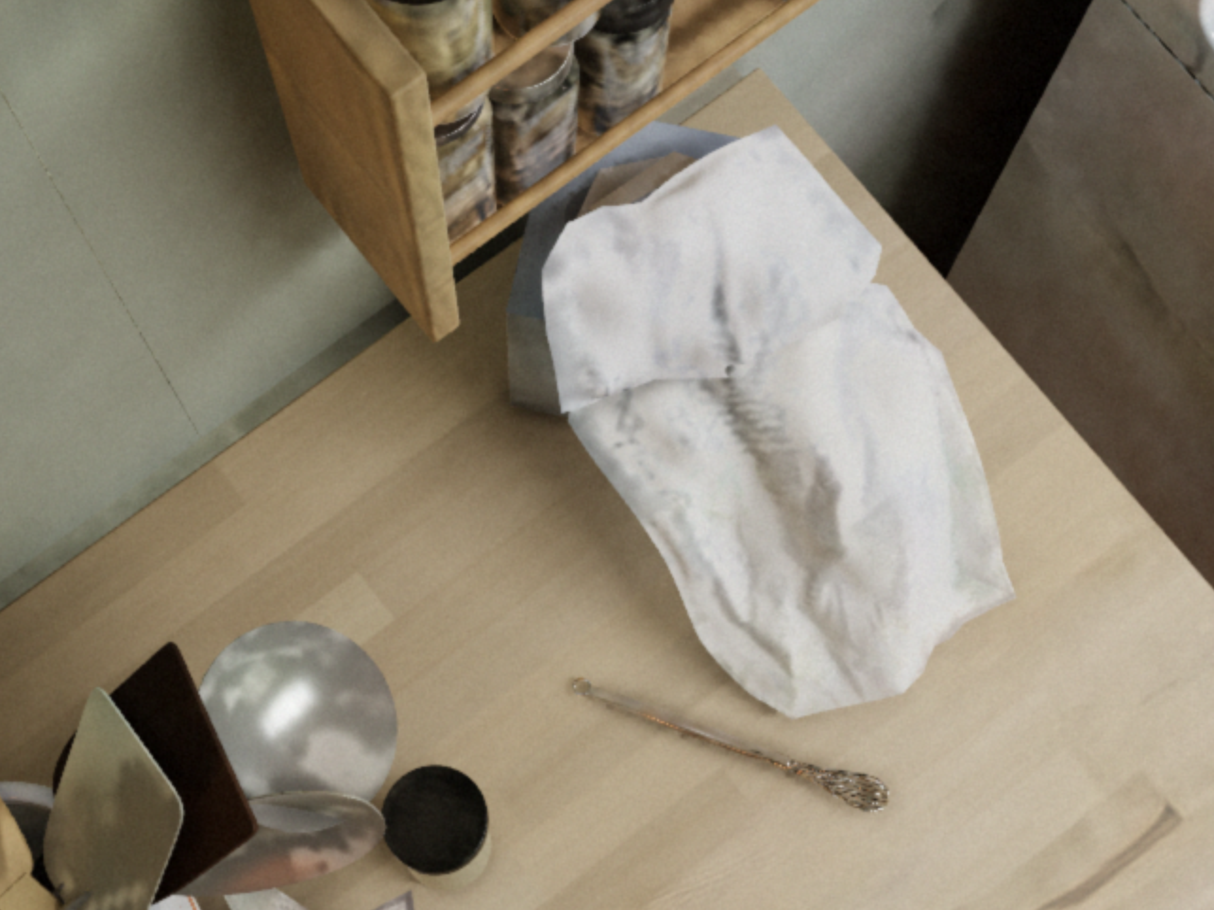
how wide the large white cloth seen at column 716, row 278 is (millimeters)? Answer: 161 millimeters wide.
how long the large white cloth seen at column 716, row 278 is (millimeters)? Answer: Roughly 290 millimeters at its longest.
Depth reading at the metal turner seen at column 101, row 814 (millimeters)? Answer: Its depth is about 778 millimeters.
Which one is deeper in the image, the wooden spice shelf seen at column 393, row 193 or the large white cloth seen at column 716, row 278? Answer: The large white cloth is further away.
